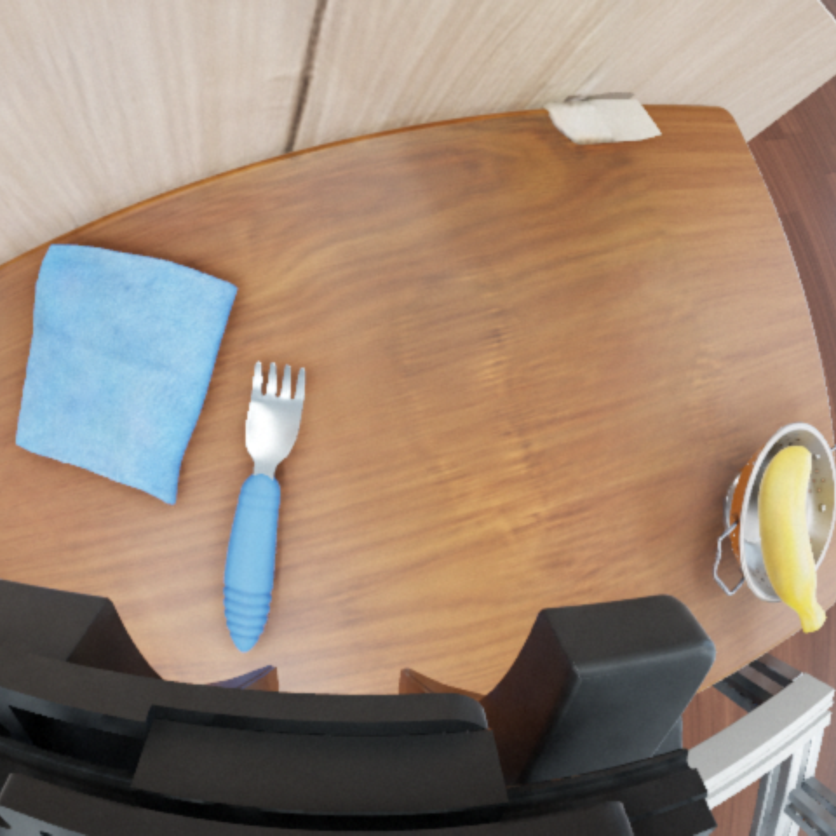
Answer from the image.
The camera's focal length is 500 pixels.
What is the distance that the fingertips are from the blue cloth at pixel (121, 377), in inches? A rough figure will do. Say it as you would aloud.
seven inches
In the direction the fingers point, how far is the blue-handled fork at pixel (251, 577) ahead of the jaws, in inches? A rough figure will do. Say it as you would aloud.
three inches
How far in front of the end effector tip, along its axis, is the spot at pixel (312, 565), in inches? A rough figure will do. Say it as you would aloud.
three inches
